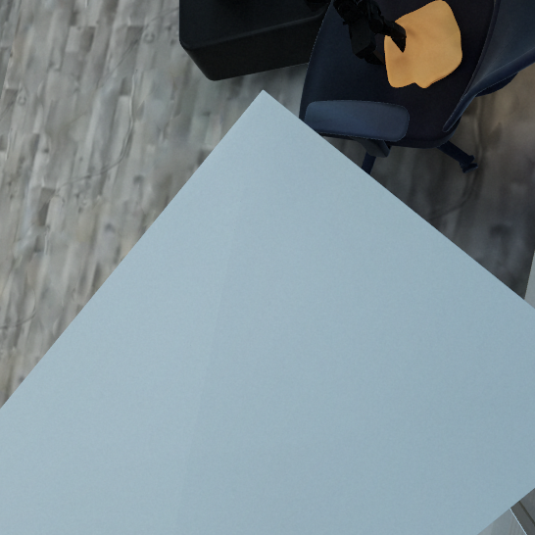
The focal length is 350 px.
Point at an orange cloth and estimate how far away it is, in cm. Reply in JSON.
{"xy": [433, 60], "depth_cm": 95.7}
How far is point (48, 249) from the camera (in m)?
1.904
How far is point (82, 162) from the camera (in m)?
1.875
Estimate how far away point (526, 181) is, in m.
1.278
